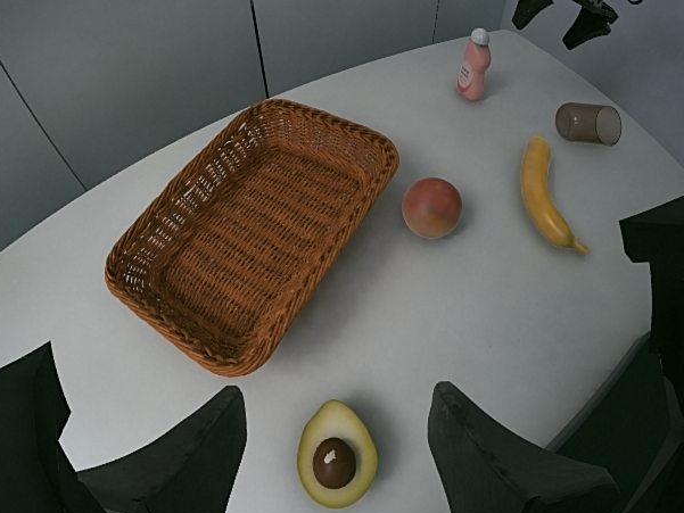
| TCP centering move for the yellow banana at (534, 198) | Right 0.232 meters, then up 0.052 meters. |
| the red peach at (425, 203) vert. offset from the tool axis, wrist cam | Up 0.043 meters. |
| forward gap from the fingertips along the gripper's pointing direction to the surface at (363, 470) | 0.104 meters. |
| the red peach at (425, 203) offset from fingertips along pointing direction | 0.262 meters. |
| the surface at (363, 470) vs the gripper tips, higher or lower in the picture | Lower. |
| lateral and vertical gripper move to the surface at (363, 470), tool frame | Right 0.024 meters, then down 0.143 meters. |
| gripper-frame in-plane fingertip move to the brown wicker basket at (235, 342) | Left 0.089 meters, then down 0.073 meters. |
